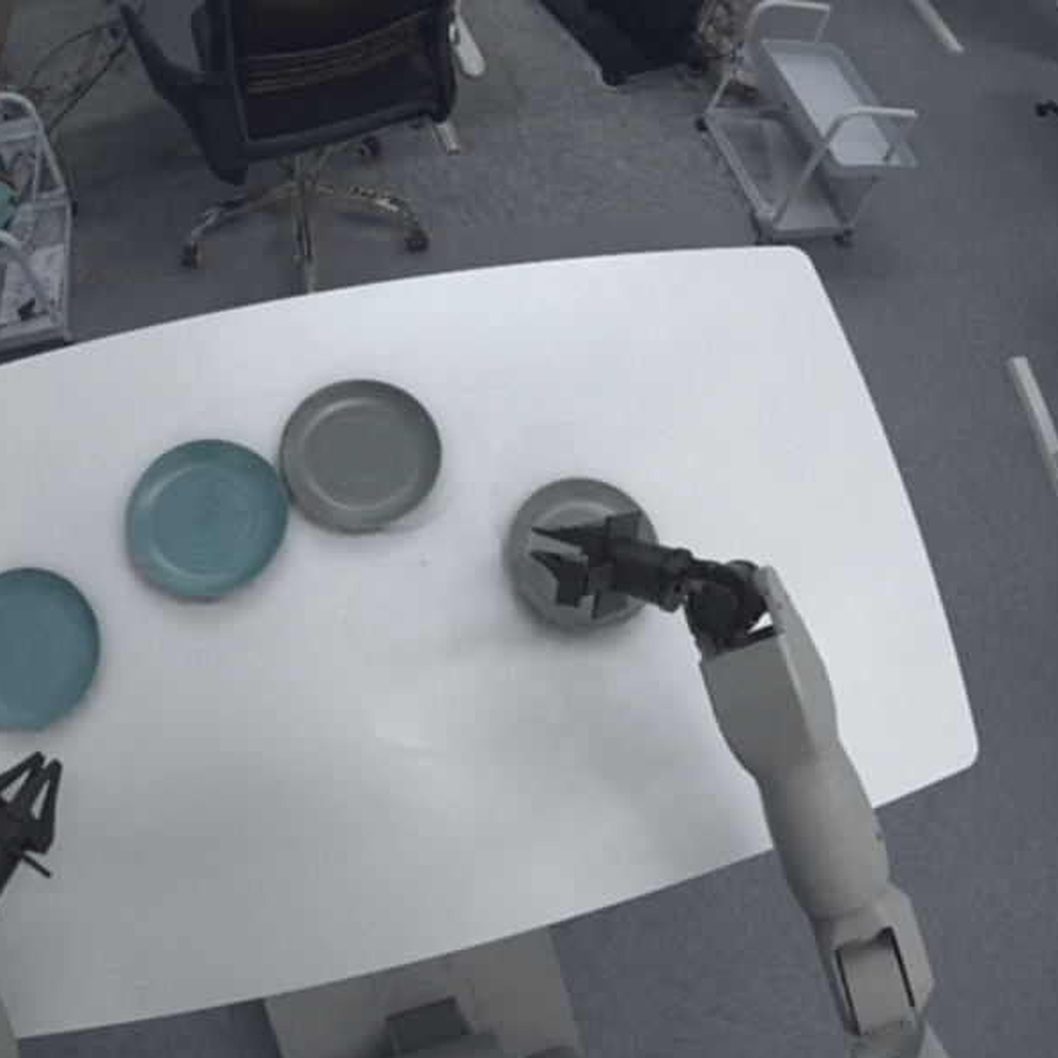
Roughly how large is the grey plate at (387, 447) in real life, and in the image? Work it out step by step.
True span ≈ 18.1 cm
Edge pixels: (282, 453), (441, 453)
Apparent span = 441 - 282 = 159 px
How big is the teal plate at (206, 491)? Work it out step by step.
True span ≈ 18.5 cm
Edge pixels: (126, 519), (288, 519)
Apparent span = 288 - 126 = 162 px
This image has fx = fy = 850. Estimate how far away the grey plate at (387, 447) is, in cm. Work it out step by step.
Depth = focal length * true span / apparent span = 850 * 18.1 / 159 = 96.8 cm
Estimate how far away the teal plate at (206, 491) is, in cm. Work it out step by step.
Depth = focal length * true span / apparent span = 850 * 18.5 / 162 = 97.1 cm
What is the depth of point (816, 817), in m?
0.691
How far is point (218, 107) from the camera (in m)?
1.229
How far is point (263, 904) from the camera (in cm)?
86.2
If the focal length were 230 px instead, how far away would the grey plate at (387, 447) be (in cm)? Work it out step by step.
Depth = focal length * true span / apparent span = 230 * 18.1 / 159 = 26.2 cm
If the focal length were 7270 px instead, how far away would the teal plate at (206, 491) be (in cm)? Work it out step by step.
Depth = focal length * true span / apparent span = 7270 * 18.5 / 162 = 830.2 cm
